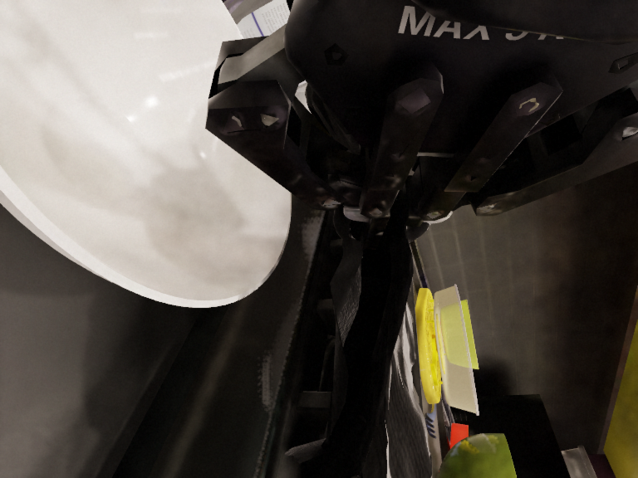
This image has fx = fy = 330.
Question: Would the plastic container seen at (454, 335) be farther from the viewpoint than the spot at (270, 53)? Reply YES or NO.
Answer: YES

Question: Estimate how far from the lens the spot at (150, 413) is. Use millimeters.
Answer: roughly 173 millimeters

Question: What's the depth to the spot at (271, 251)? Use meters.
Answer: roughly 0.190 meters

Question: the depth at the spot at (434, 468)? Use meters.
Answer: roughly 0.432 meters

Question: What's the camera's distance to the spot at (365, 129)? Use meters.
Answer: roughly 0.089 meters

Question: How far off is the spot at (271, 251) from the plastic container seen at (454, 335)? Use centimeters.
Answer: roughly 35.5 centimeters

